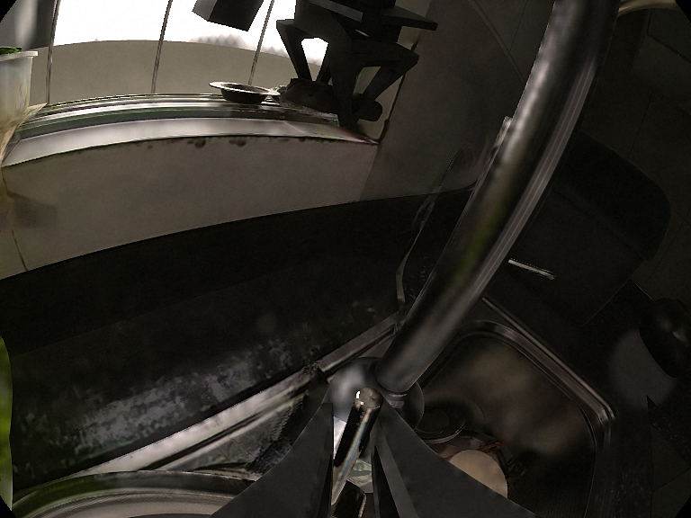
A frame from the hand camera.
sideways move needed to align with the cable?
Answer: right: 5.5 cm
sideways move needed to align with the sink strainer?
Answer: left: 9.2 cm
sideways move needed to align with pixel (263, 378)?
Answer: left: 6.4 cm
sideways move needed to align with pixel (309, 328)?
Answer: left: 3.5 cm
sideways move needed to align with pixel (124, 245)?
Answer: left: 15.6 cm
would 9 cm of forward travel leave the gripper short of the sink strainer
Answer: yes
Estimate the vertical offset, in the gripper's own frame, from the end-effector axis to the sink strainer.
Answer: up: 15.6 cm
How much more forward travel do the fingers need to be level with the cable?
Answer: 21.4 cm
